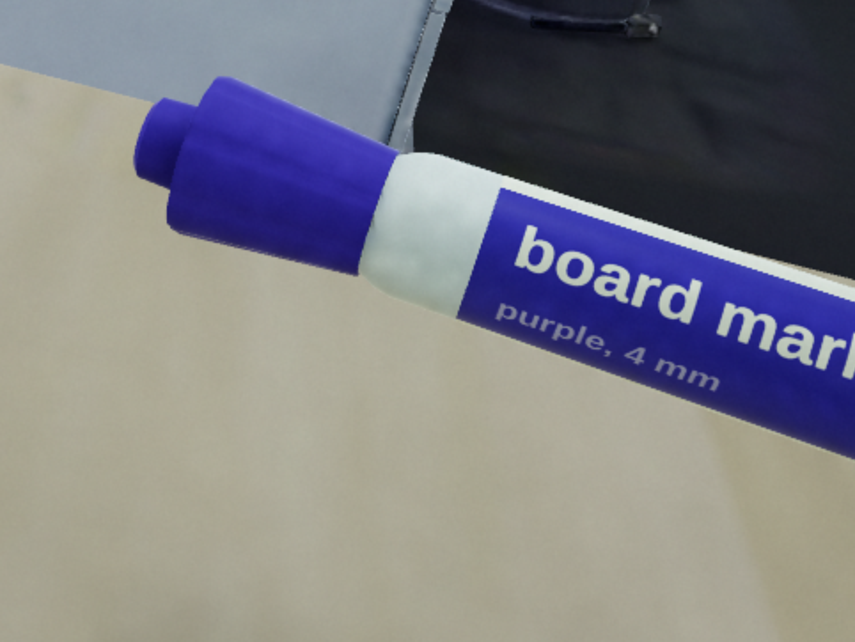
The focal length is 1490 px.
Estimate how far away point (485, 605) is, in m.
0.21
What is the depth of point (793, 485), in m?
0.26
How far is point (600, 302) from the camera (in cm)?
15.7
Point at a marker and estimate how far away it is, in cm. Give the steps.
Pixel: (568, 270)
Edges: (637, 384), (689, 235)
Apparent size = √((689 − 637)² + (384 − 235)²) = 158 px
Real size ≈ 1.7 cm
Depth = focal length × real size / apparent size = 1490 × 1.7 / 158 = 16.0 cm
